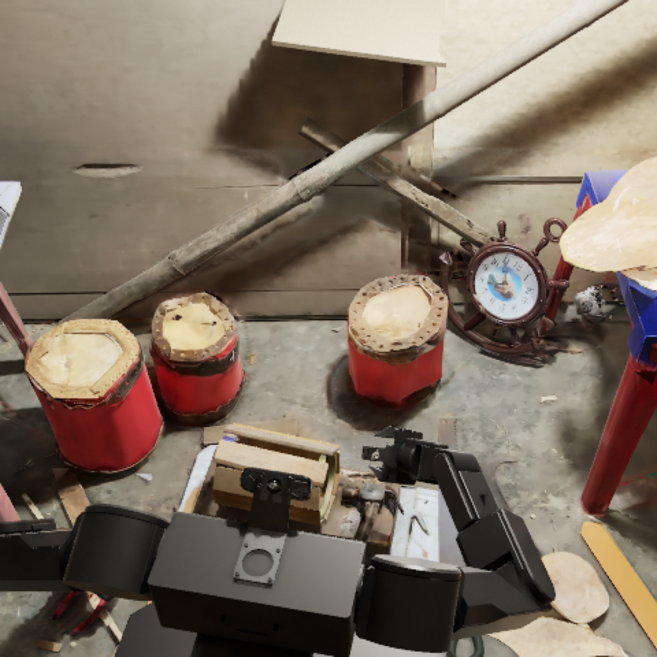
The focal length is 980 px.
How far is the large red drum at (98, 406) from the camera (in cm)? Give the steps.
Real span ~ 35.3 cm
Opposite edges: (70, 320), (120, 470)
Span in the image = sqrt((120 - 70)**2 + (470 - 320)**2) = 158 px
Depth = focal length * real span / span in the image = 980 * 35.3 / 158 = 218.9 cm
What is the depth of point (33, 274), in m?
2.45
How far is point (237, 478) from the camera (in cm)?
194.9
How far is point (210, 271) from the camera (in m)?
2.48
